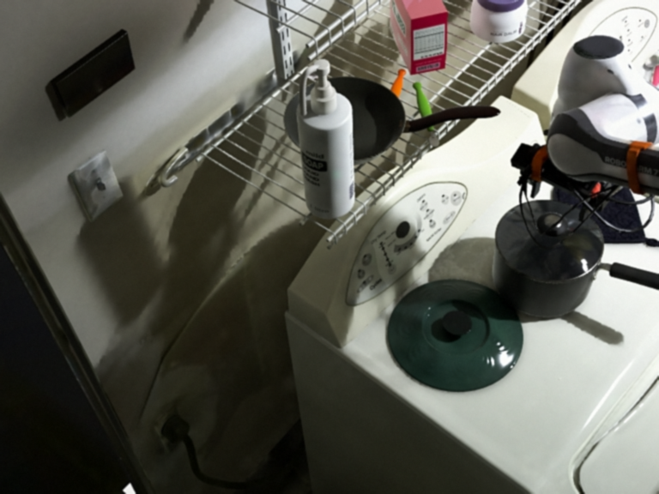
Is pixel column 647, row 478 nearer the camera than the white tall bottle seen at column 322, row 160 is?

No.

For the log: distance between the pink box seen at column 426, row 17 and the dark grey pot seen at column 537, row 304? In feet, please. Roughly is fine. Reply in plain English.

The distance is about 2 feet.

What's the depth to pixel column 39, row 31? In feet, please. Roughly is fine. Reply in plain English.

Somewhere near 4 feet.

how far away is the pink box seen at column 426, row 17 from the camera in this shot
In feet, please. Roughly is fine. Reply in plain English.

I'd say 5 feet.

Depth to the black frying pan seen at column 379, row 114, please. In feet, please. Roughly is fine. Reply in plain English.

About 5 feet.

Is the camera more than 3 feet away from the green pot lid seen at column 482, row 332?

Yes.

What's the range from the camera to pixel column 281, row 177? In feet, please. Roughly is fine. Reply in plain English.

6 feet or so.

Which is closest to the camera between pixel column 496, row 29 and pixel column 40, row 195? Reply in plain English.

Pixel column 40, row 195 is nearer the lens.

